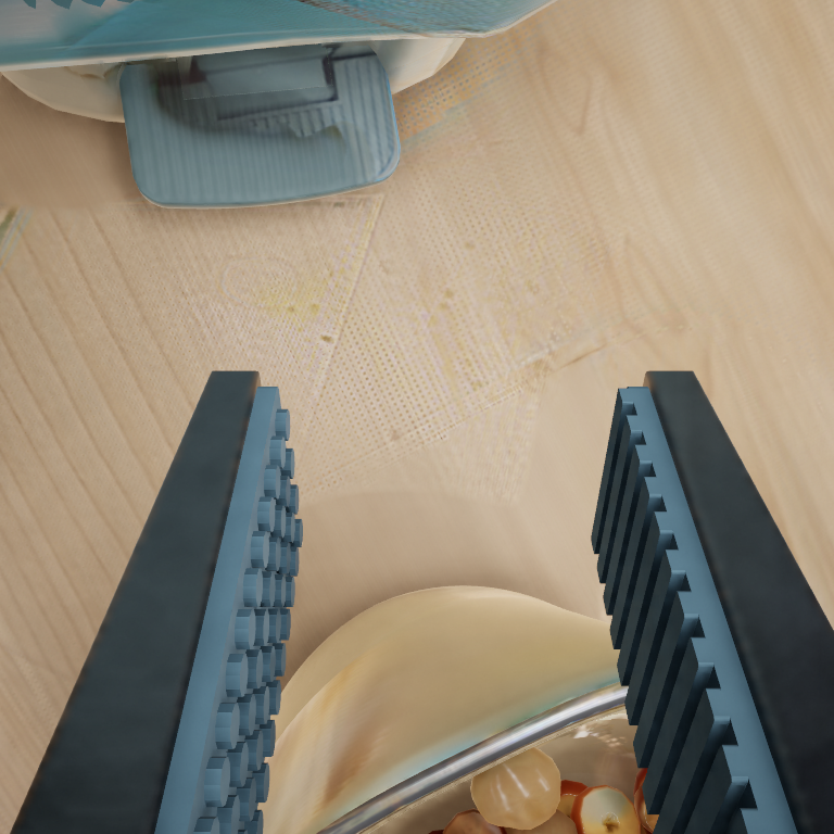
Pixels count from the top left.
What side-to-side motion aligns the claw with the spot at 166,149? Give it in cm. Just the number. Count right as positive.

-7.2

Please say distance from gripper finger tip until the spot at 470,665. Give it in cm. Just the number.

11.3

How far do the fingertips need to slide left or right to match up with the spot at 497,772? Give it in cm. Just the number. Positive means right.

+1.2

How far ahead of the fingertips, in the direction they point, is the spot at 497,772? Give it in cm. Just the number.

1.9

How far does the arm still need to advance before the fingertips are even with the spot at 166,149? Give it in cm. Just the number.

16.5

